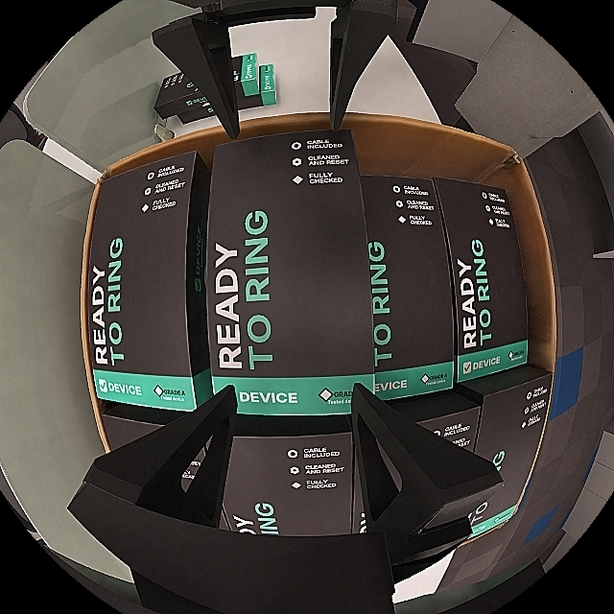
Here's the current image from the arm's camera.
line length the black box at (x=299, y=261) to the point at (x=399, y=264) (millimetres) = 93
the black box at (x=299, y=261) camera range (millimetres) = 147
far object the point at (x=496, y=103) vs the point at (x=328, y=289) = point at (x=496, y=103)
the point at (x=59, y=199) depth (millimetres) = 148
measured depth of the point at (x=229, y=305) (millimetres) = 150
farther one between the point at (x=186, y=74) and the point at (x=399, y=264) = point at (x=399, y=264)
